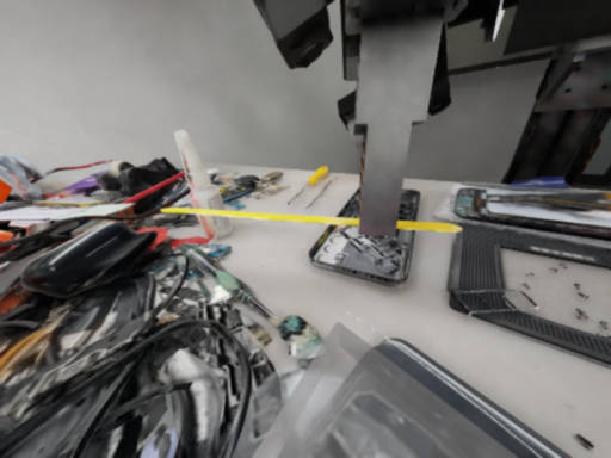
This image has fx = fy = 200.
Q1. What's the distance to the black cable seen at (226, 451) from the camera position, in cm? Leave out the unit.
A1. 5.3

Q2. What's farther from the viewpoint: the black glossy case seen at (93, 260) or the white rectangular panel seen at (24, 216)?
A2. white rectangular panel

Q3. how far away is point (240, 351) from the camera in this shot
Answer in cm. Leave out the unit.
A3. 8.0

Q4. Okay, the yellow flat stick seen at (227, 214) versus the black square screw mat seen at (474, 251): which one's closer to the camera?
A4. yellow flat stick

